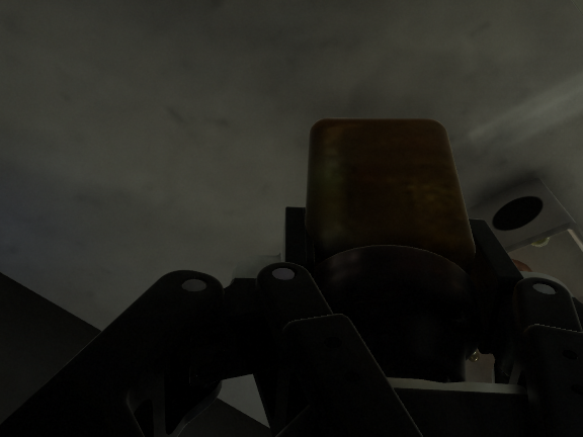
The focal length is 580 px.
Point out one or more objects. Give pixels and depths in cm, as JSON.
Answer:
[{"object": "small amber bottle", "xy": [414, 171], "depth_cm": 15.8}]

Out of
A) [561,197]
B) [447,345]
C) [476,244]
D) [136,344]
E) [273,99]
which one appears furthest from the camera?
[561,197]

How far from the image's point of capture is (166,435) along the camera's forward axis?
0.358 feet

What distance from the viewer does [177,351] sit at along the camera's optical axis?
4.63 inches

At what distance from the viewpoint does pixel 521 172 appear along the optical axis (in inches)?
8.94

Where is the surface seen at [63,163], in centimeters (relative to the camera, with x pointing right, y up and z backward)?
(-9.1, 2.2, -23.4)

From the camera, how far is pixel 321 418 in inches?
3.32

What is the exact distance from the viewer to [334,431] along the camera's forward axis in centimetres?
8.0

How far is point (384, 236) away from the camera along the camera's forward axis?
0.467 feet

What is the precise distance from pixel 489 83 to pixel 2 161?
0.19 meters

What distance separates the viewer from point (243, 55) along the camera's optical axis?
19.7 cm

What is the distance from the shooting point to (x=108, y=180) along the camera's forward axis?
0.787 ft

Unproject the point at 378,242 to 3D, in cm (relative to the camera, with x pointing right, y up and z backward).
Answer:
(2.1, -0.6, -14.2)

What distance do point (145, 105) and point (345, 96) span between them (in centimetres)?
7.3

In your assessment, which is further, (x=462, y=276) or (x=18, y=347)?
(x=18, y=347)

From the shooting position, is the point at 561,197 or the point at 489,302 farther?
the point at 561,197

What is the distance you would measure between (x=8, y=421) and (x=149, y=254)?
7.55 inches

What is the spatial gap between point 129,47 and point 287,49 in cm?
5.3
